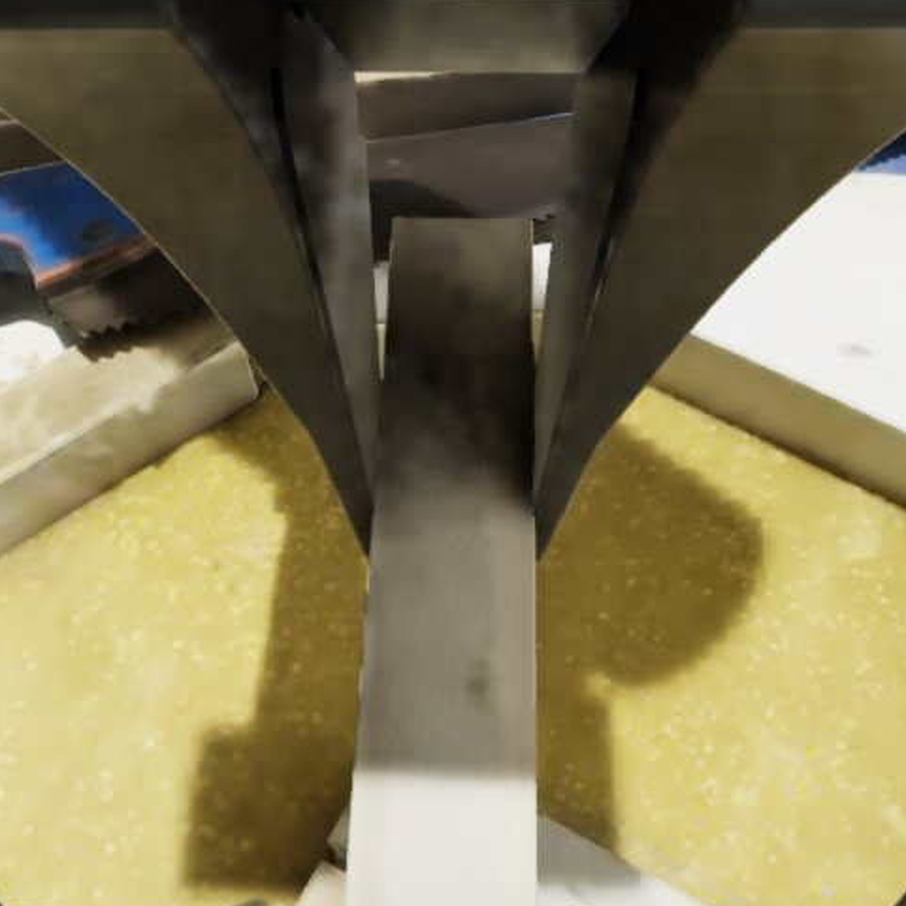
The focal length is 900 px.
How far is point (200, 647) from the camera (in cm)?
23.3
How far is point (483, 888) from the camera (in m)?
0.123
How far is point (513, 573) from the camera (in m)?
0.141
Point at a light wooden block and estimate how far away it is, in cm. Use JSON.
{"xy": [405, 844], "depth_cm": 12.6}
